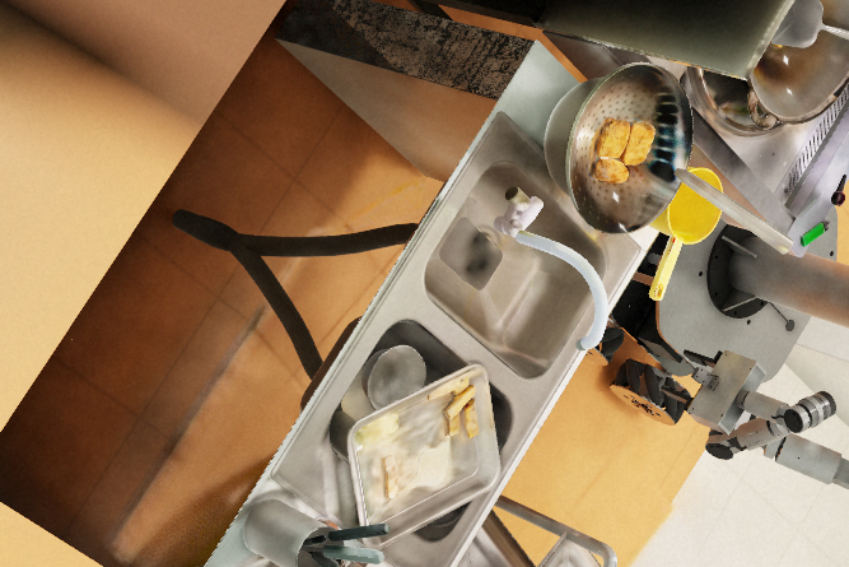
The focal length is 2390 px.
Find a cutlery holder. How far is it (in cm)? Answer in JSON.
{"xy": [276, 539], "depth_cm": 404.1}
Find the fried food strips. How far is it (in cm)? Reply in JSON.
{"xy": [470, 393], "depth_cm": 438.9}
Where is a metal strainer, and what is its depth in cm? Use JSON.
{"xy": [609, 201], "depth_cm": 431.8}
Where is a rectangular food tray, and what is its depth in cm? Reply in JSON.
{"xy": [458, 470], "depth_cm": 442.1}
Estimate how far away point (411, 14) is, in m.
4.574
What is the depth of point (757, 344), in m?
5.493
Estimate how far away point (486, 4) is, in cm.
445.8
